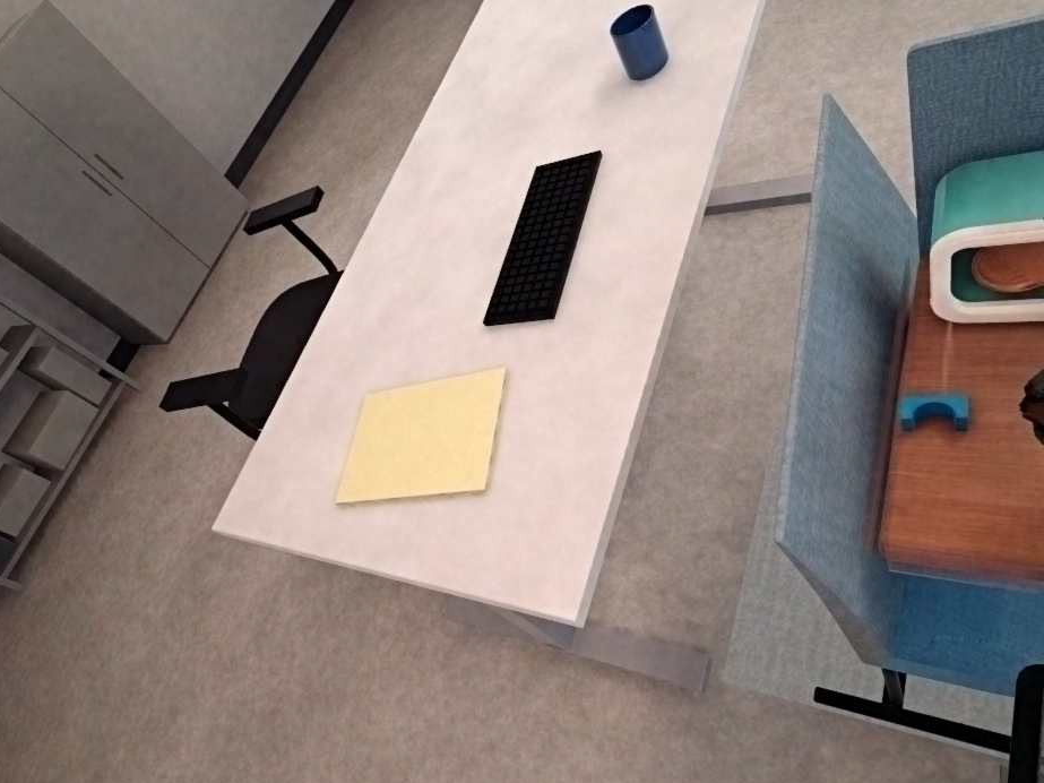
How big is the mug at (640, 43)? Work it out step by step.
Actual size ≈ 12.1 cm
Edge pixels: (627, 10), (653, 75)
Size in the image = √((653 - 627)² + (75 - 10)²) = 70 px
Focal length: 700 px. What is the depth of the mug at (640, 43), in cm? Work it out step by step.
Depth = focal length · actual size / size in the image = 700 · 12.1 / 70 = 121.0 cm
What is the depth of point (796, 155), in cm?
195.0
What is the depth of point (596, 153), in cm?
121.5
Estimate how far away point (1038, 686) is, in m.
0.64
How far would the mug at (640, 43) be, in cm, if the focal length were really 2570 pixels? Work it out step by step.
Depth = focal length · actual size / size in the image = 2570 · 12.1 / 70 = 444.2 cm
